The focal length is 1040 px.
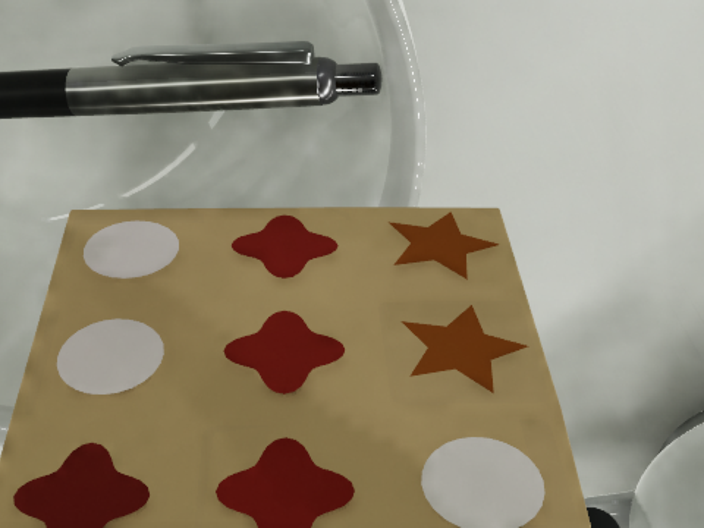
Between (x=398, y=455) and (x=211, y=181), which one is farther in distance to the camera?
(x=211, y=181)

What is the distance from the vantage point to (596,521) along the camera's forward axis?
12.1cm

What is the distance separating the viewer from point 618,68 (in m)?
0.26

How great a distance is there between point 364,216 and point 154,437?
42 mm

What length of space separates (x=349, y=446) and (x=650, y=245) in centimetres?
21.8

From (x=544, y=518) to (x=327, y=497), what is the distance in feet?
0.06

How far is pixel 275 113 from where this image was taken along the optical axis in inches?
9.62

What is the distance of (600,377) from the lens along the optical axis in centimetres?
33.1

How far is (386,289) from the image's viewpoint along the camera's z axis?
117mm

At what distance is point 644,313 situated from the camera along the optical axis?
0.31 m

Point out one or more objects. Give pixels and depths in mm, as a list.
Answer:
- grey ballpoint pen [319, 82]: 185 mm

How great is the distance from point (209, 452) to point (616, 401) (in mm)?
261

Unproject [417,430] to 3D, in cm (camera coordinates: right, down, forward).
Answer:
(0.6, 1.6, 10.0)

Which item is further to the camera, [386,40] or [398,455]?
[386,40]

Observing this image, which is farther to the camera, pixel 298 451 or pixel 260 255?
pixel 260 255

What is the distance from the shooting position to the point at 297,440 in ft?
0.32

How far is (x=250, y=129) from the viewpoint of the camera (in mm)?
249

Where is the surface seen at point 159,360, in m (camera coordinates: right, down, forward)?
(-0.020, 0.010, 0.106)
